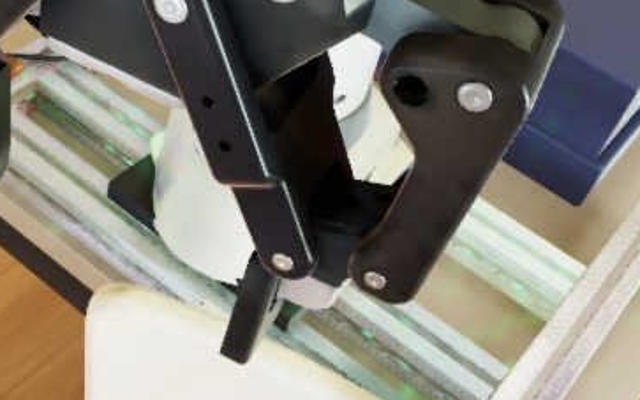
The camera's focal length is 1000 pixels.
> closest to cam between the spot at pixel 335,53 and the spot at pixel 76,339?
the spot at pixel 335,53
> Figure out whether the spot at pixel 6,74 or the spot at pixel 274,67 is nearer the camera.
the spot at pixel 274,67
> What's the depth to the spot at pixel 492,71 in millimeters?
152 mm
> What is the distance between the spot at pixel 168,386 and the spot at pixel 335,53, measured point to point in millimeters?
208 mm
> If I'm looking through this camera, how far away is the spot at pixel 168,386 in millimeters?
518 mm
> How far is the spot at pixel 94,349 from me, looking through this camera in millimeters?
510 mm
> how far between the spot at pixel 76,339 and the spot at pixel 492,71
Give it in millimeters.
1463 mm
